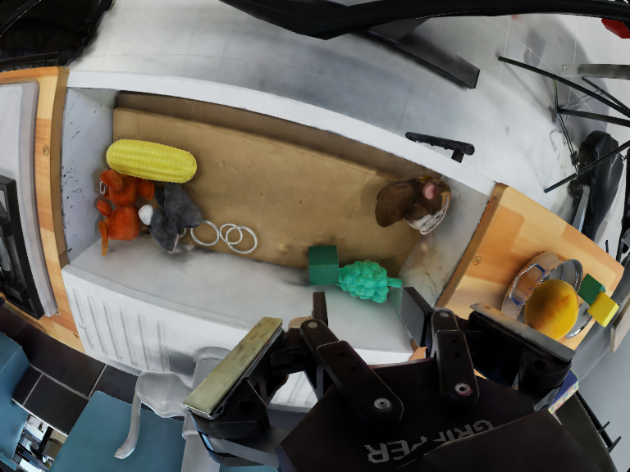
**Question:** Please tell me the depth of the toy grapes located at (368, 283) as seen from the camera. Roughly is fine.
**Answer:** It's roughly 0.26m from the lens.

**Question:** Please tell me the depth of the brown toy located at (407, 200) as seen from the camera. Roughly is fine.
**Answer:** It's roughly 0.21m from the lens.

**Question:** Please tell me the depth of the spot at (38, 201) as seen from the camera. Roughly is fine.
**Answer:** It's roughly 0.13m from the lens.

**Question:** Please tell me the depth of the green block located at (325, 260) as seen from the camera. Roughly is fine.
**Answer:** It's roughly 0.26m from the lens.

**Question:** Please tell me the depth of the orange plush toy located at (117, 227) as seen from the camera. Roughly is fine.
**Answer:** It's roughly 0.20m from the lens.

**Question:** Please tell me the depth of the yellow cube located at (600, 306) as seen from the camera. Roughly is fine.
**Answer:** It's roughly 0.18m from the lens.

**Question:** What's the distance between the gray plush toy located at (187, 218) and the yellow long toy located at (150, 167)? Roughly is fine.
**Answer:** Around 0.06m.

